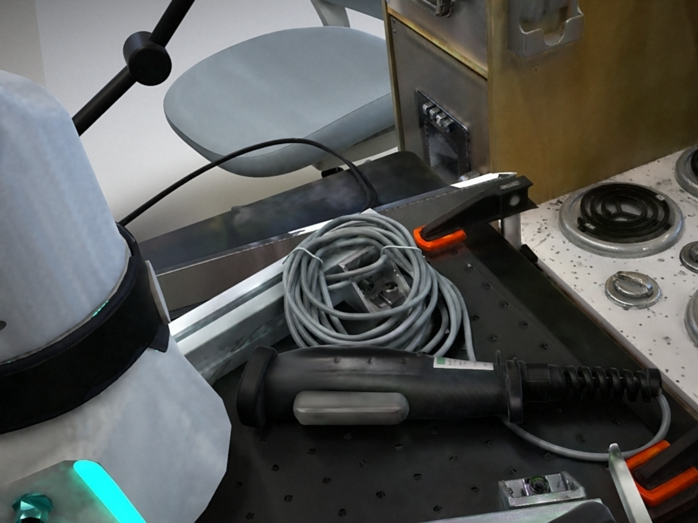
Q: How far is the coiled grey cable at column 310, row 285 from me, looking through this camera?
A: About 54.5 cm.
Q: How much distance separates the camera from the stove knob at column 623, row 281?
A: About 75.9 cm.
Q: Looking at this photo, is the black cylinder at column 479, row 388 or pixel column 123, row 472 farther from where the picture was taken?
A: The black cylinder at column 479, row 388.
Q: What's the depth of pixel column 492, row 166 in this frame?
A: About 84.7 cm.
Q: What's the camera depth reading for pixel column 305, row 77?
A: About 144.9 cm.
Q: What's the length of the vector from the stove knob at column 623, row 281 to pixel column 305, row 77?
A: About 86.5 cm.
